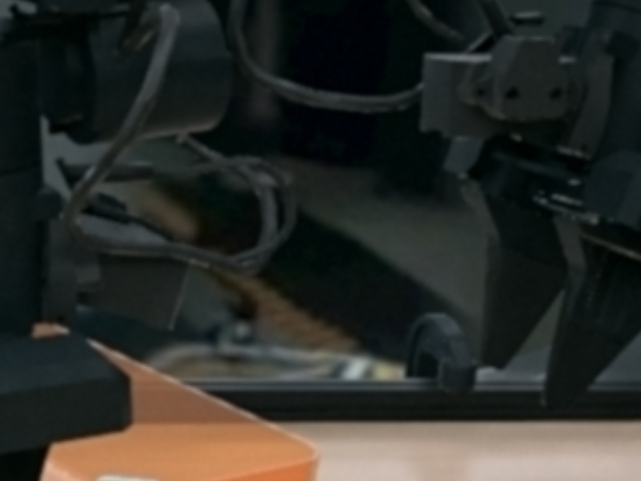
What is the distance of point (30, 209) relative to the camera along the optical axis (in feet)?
2.217

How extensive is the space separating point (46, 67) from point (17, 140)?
44 mm

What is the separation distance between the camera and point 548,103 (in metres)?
0.700

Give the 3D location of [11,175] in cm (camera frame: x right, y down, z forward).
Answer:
(-11.5, -2.4, 66.6)

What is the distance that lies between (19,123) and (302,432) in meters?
0.356

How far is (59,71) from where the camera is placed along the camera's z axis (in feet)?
2.262

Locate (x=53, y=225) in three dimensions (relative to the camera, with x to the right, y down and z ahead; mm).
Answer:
(-101, -6, 681)

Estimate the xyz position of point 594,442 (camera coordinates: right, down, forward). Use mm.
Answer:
(151, 111, 1000)

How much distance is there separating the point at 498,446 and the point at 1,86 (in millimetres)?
421

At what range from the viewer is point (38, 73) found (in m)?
0.677

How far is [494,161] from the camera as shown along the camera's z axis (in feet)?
2.644

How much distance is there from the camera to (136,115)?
23.97 inches

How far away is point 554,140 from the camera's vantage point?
29.11 inches

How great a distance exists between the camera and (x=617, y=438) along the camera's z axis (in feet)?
3.315

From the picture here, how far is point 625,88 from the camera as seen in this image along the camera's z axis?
2.390 ft
